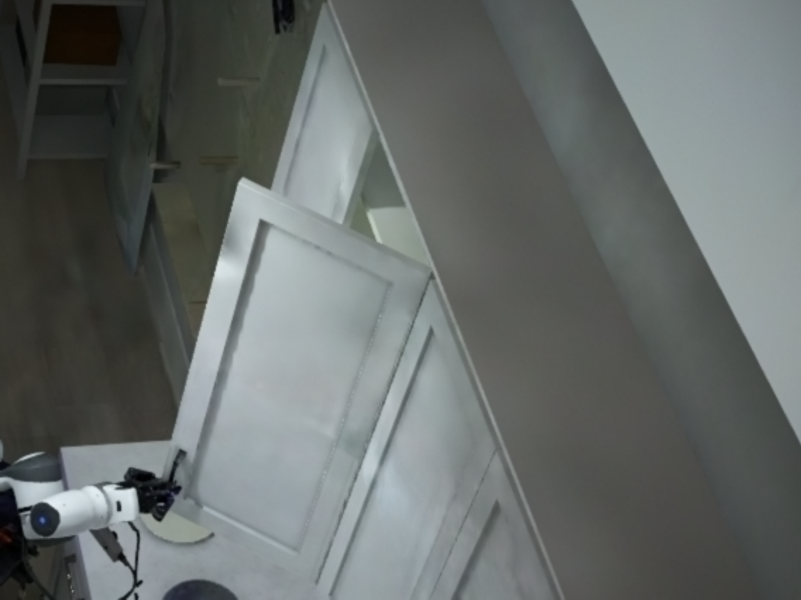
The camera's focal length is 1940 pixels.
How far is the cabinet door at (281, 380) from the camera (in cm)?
384.0
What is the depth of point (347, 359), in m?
3.648
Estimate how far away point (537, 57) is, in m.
3.739
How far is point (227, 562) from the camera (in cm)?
470.0
